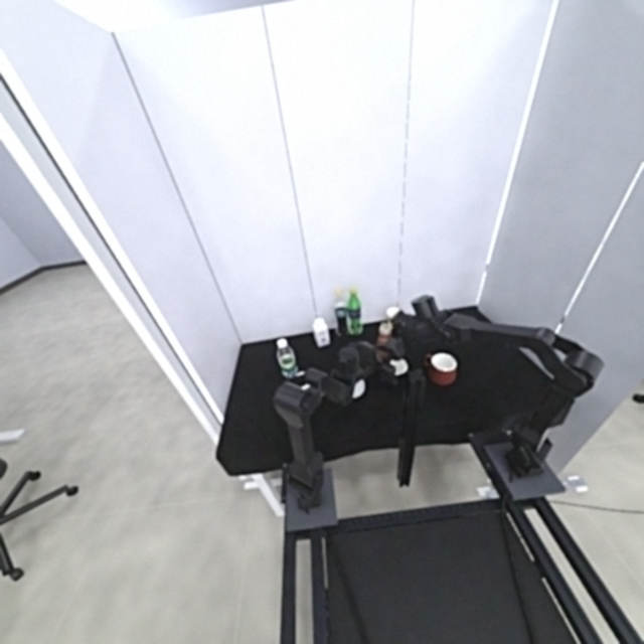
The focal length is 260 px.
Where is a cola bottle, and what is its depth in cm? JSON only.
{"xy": [340, 304], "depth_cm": 116.3}
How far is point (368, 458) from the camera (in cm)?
152.5
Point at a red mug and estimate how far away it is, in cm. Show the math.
Position in the image: (444, 374)
Edges: (440, 354), (440, 385)
Span in the image = 385 - 354 = 31 px
Real span ~ 11.5 cm
Depth = focal length * real span / span in the image = 260 * 11.5 / 31 = 96.5 cm
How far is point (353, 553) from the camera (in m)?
0.67
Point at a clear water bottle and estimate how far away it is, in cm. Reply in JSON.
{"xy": [287, 362], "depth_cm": 104.7}
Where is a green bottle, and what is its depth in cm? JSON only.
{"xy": [354, 302], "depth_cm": 115.8}
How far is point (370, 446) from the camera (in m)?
0.89
